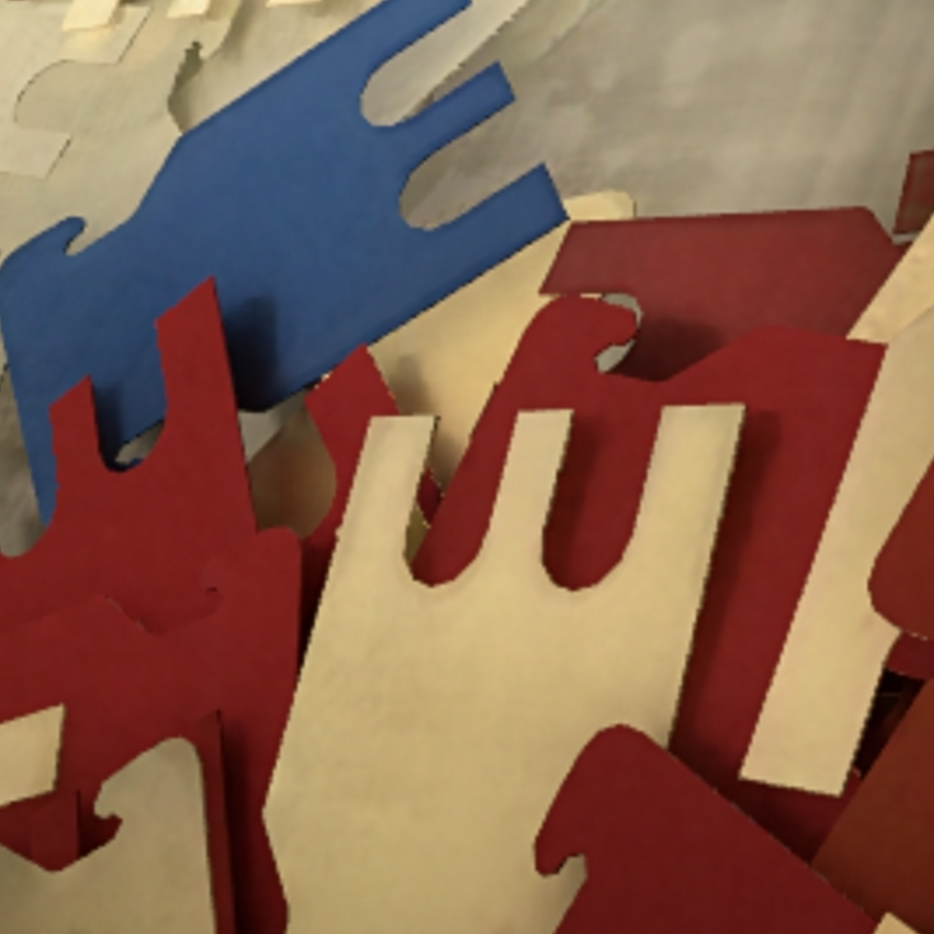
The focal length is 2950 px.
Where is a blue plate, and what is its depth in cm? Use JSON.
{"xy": [313, 159], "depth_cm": 39.4}
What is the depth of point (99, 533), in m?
0.371
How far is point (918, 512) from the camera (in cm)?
26.7
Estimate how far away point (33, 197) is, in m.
0.437
